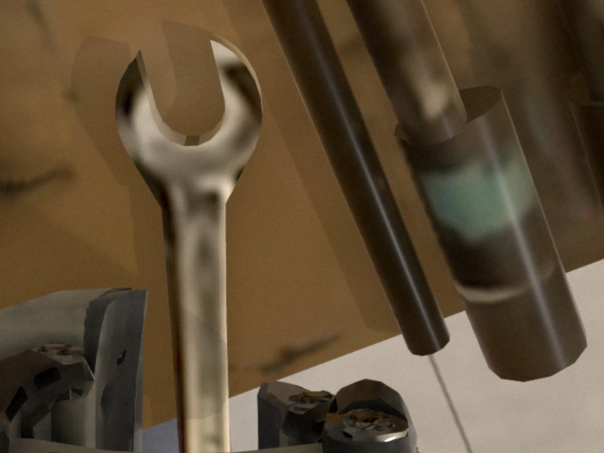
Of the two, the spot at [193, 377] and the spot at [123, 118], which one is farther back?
The spot at [193, 377].
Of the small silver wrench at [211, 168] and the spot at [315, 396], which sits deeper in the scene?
The small silver wrench at [211, 168].
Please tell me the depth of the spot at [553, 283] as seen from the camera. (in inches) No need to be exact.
6 in.
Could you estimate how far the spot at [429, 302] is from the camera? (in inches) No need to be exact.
7 in.
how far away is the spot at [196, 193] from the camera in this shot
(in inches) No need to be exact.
6 in.
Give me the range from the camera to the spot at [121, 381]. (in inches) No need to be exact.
6 in.
